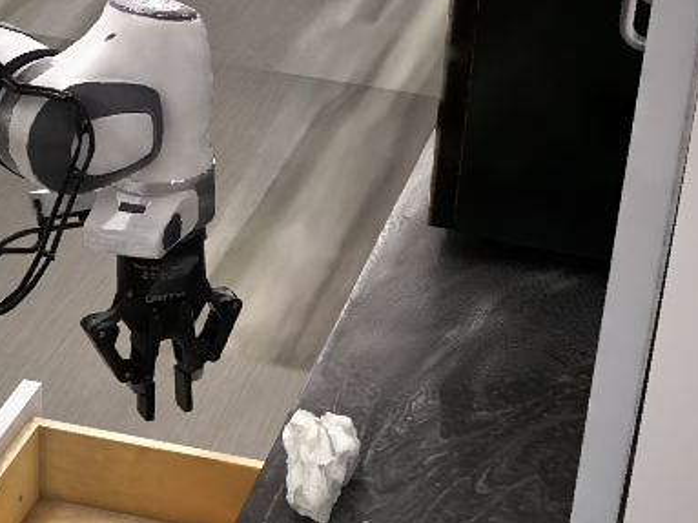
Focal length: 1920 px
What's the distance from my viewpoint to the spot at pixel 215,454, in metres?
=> Around 1.77 metres.
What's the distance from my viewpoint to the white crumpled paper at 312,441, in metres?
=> Around 1.58 metres.
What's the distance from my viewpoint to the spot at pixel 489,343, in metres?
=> Around 1.85 metres.
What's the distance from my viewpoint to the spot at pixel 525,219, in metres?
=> Around 1.97 metres.
